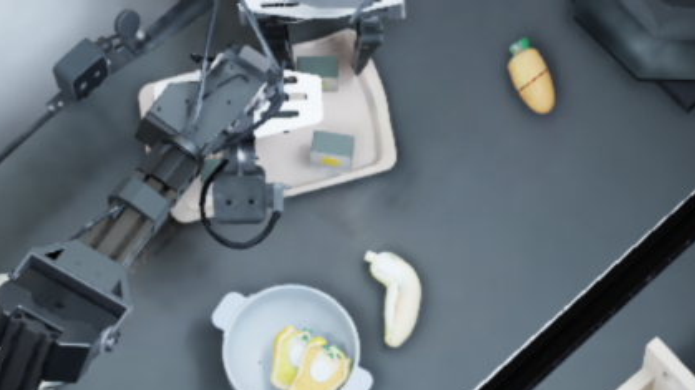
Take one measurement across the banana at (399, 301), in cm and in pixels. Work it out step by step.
True span ≈ 7.9 cm
Edge pixels: (387, 252), (408, 334)
Apparent span = √((408 - 387)² + (334 - 252)²) = 85 px
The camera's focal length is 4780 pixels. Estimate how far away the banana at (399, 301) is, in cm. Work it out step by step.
Distance = focal length × true span / apparent span = 4780 × 7.9 / 85 = 444.3 cm
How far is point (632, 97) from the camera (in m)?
4.394
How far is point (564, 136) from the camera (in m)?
4.386
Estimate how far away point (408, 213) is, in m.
4.370
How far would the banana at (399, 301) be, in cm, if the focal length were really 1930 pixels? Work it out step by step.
Distance = focal length × true span / apparent span = 1930 × 7.9 / 85 = 179.4 cm
